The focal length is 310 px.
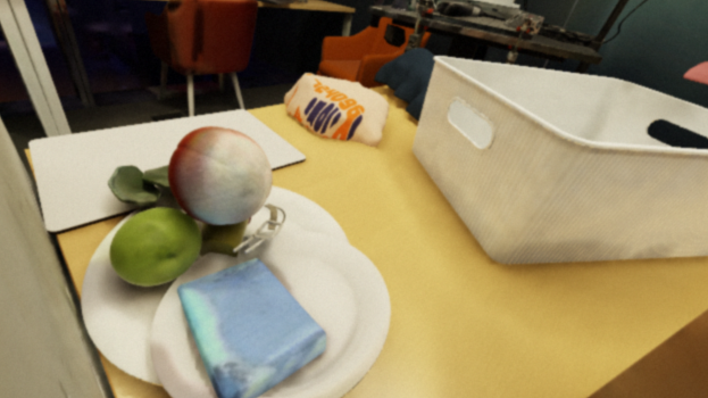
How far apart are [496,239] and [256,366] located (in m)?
0.278

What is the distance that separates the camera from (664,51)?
1.529 metres

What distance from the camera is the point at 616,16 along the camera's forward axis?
0.818m

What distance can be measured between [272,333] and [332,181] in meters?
0.257

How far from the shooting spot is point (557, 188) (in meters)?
0.293

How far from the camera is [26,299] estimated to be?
0.353 ft

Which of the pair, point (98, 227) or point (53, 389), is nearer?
point (53, 389)

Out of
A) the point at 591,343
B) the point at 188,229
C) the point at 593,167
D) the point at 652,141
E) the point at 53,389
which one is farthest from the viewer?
the point at 652,141

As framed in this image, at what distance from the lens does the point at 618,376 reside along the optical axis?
0.746 feet

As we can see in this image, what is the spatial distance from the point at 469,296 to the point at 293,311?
0.184m

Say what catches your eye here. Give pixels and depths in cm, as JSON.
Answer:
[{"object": "blue sponge", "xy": [228, 325], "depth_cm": 20.9}, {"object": "green rounded toy", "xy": [160, 230], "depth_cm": 22.5}, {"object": "white box", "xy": [515, 167], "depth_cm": 32.3}, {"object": "crumpled cloth", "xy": [319, 104], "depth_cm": 53.6}]

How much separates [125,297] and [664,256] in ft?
1.997

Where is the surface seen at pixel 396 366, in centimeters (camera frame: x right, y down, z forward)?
(3.1, 12.8, 25.0)

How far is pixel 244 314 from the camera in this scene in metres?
0.220

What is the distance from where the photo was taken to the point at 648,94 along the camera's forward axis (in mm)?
532

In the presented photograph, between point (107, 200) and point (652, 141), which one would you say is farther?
point (652, 141)

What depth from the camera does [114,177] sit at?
30.4 cm

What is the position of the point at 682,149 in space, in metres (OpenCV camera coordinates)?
(0.287, -0.045, 0.286)
